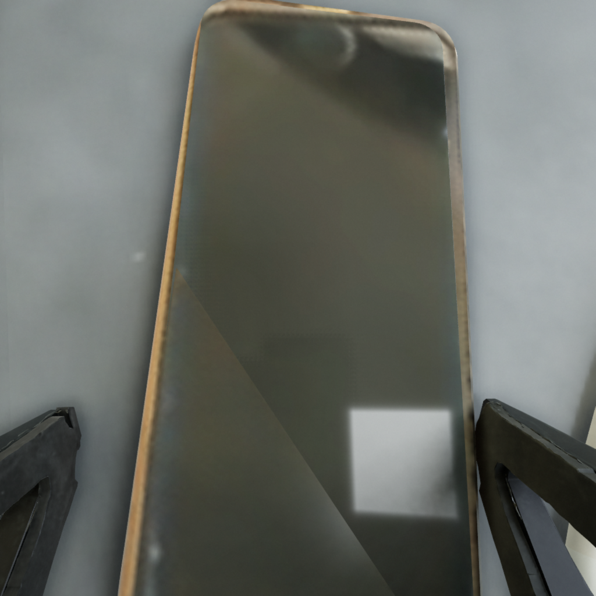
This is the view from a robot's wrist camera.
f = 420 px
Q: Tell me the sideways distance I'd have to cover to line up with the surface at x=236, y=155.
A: left by 0.009 metres
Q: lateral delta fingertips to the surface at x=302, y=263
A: right by 0.006 metres
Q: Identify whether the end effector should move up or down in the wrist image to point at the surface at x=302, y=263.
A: up
